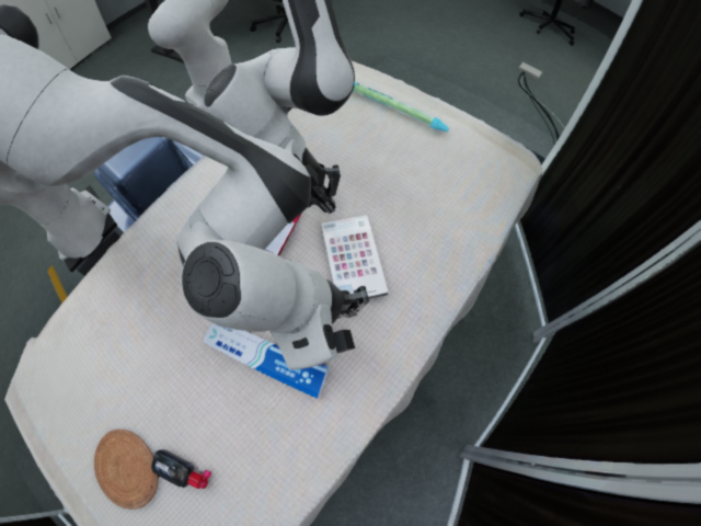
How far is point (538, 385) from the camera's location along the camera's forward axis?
98.7 cm

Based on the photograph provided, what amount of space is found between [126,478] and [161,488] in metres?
0.077

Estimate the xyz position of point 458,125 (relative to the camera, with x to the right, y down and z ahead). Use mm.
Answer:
(287, -365, 858)

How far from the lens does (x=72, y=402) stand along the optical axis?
0.545 m

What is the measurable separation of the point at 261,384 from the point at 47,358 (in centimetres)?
54.2

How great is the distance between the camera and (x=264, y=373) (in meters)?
0.563

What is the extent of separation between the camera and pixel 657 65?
53.8 cm

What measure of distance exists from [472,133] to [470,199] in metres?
0.228

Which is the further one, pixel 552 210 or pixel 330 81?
pixel 552 210

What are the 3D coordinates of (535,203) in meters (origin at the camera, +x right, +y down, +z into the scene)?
(0.757, -0.245, 1.296)

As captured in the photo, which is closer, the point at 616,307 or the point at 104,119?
the point at 104,119

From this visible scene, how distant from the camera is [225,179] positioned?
14.17 inches

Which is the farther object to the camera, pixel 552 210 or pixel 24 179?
pixel 552 210

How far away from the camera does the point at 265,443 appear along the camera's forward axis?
53.9 centimetres

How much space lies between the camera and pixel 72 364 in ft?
1.905

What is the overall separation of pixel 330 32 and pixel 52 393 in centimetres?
88.5

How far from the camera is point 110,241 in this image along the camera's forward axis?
0.728m
